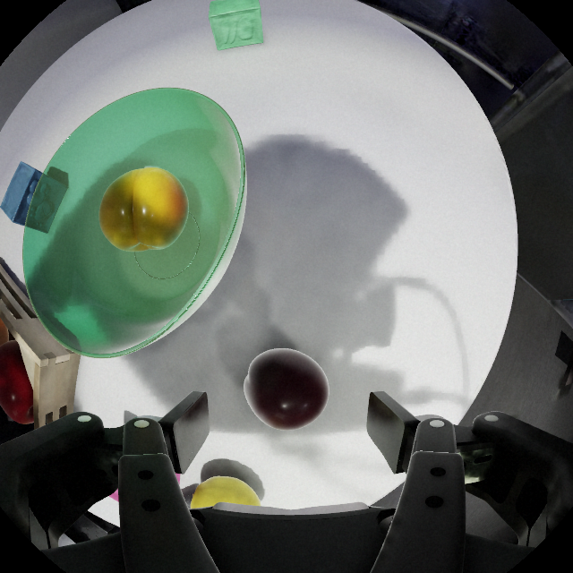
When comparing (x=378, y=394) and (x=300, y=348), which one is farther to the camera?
(x=300, y=348)

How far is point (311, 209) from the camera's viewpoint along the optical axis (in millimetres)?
176

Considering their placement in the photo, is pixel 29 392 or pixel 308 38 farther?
pixel 308 38

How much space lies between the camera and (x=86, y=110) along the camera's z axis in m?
0.18

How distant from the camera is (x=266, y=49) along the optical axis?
0.614 ft

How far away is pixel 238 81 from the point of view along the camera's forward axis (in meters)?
0.18

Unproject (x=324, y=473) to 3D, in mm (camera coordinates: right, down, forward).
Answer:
(32, 155, 164)

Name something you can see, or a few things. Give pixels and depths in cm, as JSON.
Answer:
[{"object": "dark red plum", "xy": [273, 381], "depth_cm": 12.4}, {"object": "green block", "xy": [239, 14], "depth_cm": 14.2}, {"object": "yellow fruit", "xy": [127, 216], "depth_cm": 11.6}]

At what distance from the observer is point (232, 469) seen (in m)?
0.17

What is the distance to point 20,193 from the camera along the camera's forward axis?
0.416 feet

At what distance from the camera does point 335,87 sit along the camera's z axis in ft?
0.60

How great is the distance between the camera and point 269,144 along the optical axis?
0.588 ft

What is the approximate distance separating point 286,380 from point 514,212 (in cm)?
27.8

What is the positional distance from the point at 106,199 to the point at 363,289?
0.18 metres

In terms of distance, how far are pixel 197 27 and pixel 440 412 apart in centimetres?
53.2

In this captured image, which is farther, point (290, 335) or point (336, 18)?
point (336, 18)

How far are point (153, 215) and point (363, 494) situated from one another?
0.27m

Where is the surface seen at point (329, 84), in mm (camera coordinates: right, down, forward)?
(41, -196, 184)
